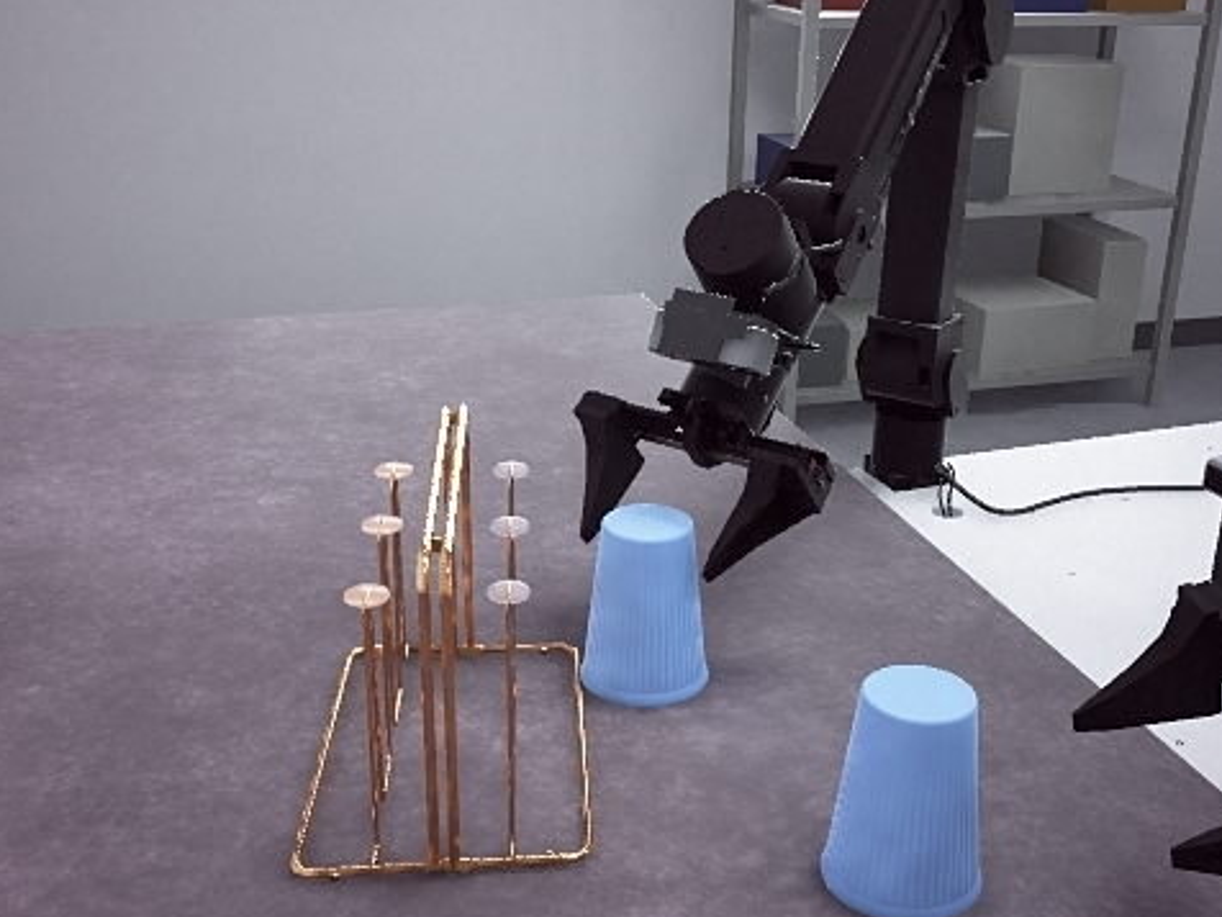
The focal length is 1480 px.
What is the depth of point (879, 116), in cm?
97.0
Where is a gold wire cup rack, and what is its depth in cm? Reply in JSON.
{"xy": [458, 466], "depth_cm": 77.6}
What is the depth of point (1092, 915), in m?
0.713
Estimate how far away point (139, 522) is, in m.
1.117
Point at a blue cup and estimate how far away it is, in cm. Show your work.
Location: (915, 723)
Edge pixels: (837, 794), (977, 794)
Span in pixels = 977 - 837 = 140 px
Actual span ≈ 6.6 cm
Distance = focal length · actual span / span in pixels = 1480 · 6.6 / 140 = 69.8 cm
